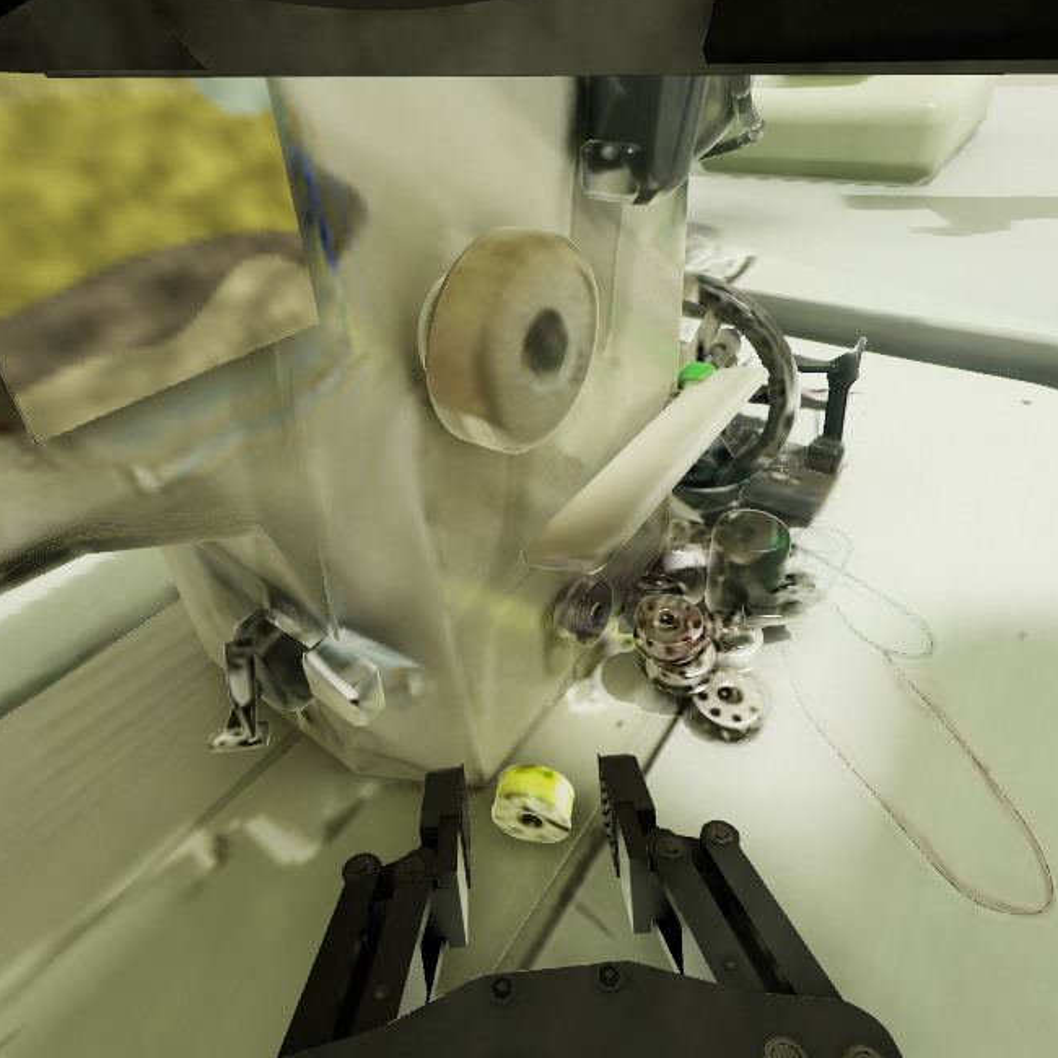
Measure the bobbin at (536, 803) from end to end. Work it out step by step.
Real size ≈ 1.9 cm
Edges: (496, 796), (570, 809)
Apparent size = sqrt((570 - 496)^2 + (809 - 796)^2) = 75 px
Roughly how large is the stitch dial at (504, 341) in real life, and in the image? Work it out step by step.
Real size ≈ 3.9 cm
Edges: (484, 445), (528, 227)
Apparent size = sqrt((528 - 484)^2 + (445 - 227)^2) = 222 px
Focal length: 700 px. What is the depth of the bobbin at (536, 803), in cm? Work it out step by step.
Distance from the camera = focal length * real size / apparent size = 700 * 1.9 / 75 = 17.7 cm
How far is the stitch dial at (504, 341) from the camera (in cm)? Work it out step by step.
Distance from the camera = focal length * real size / apparent size = 700 * 3.9 / 222 = 12.3 cm
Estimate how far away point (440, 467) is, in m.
0.15
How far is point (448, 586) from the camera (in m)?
0.16
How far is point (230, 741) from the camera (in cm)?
17.4
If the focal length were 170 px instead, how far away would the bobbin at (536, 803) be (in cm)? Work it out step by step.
Distance from the camera = focal length * real size / apparent size = 170 * 1.9 / 75 = 4.3 cm
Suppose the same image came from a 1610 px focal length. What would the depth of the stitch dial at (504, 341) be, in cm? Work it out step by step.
Distance from the camera = focal length * real size / apparent size = 1610 * 3.9 / 222 = 28.3 cm
